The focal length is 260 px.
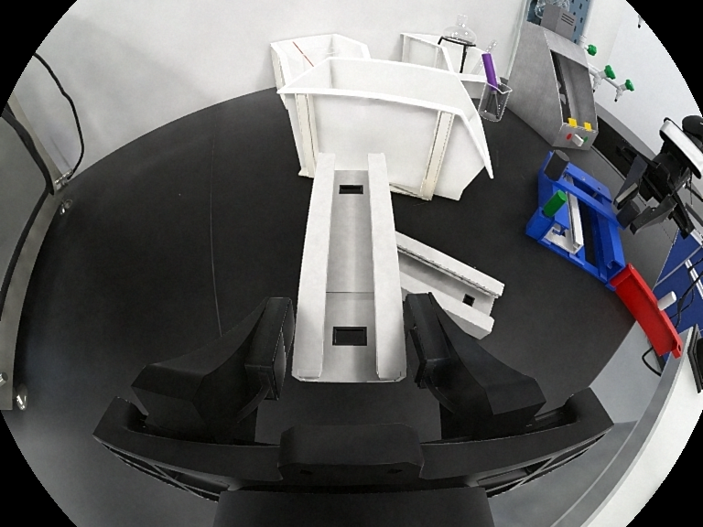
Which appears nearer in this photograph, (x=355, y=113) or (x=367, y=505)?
(x=367, y=505)

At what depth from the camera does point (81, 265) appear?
236 millimetres

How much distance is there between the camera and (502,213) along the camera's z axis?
27.1cm

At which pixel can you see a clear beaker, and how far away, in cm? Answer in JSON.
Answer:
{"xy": [493, 98], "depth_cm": 36.5}

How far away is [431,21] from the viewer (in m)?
0.443

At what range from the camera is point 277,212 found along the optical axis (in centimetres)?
27.0

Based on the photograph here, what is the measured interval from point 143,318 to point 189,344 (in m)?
0.071

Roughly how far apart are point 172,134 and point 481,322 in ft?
1.988

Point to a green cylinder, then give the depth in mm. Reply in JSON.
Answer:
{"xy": [561, 200], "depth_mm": 197}

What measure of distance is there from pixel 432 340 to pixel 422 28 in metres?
0.739

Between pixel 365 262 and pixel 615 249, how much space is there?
30.6 centimetres

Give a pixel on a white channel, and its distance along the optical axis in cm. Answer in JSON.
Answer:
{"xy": [360, 241], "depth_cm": 15.7}

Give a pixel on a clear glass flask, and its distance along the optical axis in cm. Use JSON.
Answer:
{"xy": [466, 35], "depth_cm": 35.2}

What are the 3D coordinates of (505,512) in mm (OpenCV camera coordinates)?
(265, 428, 245)

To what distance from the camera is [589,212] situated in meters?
0.277

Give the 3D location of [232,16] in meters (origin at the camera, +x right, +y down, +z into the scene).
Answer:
(-0.239, -0.494, 0.319)

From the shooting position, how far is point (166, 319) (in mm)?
203

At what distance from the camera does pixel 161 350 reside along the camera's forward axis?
0.186 meters

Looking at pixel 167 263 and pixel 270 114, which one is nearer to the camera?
pixel 167 263

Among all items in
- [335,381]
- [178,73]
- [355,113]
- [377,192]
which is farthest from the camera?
[178,73]

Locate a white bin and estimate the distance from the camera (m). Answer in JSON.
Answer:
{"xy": [408, 112], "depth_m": 0.209}

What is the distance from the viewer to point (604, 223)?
226 mm
